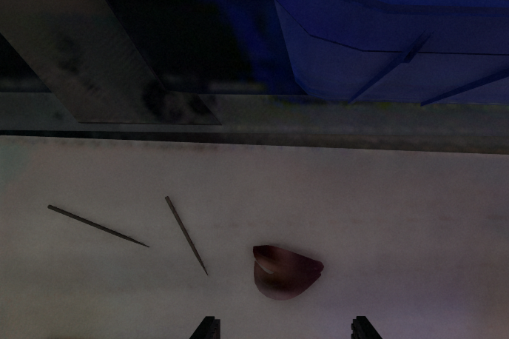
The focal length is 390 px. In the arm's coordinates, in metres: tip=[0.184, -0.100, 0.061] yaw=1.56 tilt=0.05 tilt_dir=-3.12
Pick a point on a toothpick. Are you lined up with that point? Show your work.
Toothpick: at (66, 214)
Where the gripper would land: (285, 298)
Offset right in the picture: about -0.153 m
Offset up in the picture: about 0.058 m
Picture right, in the arm's axes = (cos(yaw), sin(yaw)) = (cos(1.56), sin(1.56)) = (0.011, 1.000)
Picture up, in the arm's axes = (-sin(yaw), cos(yaw)) = (-1.000, 0.011)
Move = offset right * picture right + offset up * picture up = -0.153 * (0.011, 1.000) + 0.058 * (-1.000, 0.011) = (-0.060, -0.152) m
Goal = tip + move = (0.184, -0.100) + (-0.060, -0.152) = (0.124, -0.252) m
Length of the move = sqrt((-0.060)^2 + (-0.152)^2) = 0.163 m
Lined up (within 0.02 m)? 0.163 >= 0.02, so no
